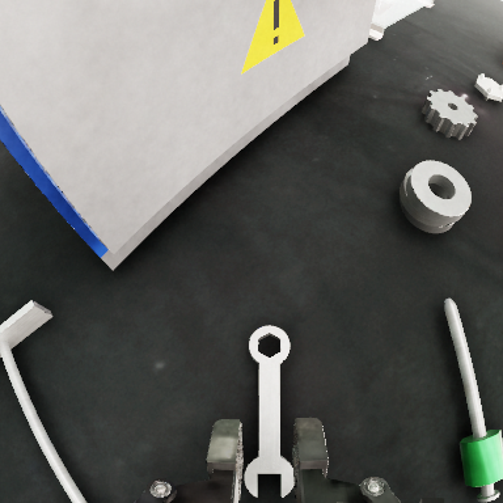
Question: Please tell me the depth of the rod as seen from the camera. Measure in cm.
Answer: 11 cm.

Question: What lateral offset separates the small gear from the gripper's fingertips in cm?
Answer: Right by 13 cm.

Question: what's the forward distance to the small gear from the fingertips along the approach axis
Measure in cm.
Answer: 13 cm.

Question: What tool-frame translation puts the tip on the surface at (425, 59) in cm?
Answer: Right by 14 cm, up by 19 cm and forward by 21 cm.

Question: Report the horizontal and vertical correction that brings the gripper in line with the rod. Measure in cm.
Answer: Right by 9 cm and down by 3 cm.

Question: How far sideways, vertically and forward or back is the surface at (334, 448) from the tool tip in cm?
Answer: Right by 3 cm, down by 3 cm and forward by 3 cm.

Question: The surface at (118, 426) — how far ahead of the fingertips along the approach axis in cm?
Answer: 3 cm.

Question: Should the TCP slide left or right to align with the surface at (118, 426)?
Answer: Left.

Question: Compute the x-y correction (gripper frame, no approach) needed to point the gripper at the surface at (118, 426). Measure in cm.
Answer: Left by 7 cm and down by 3 cm.

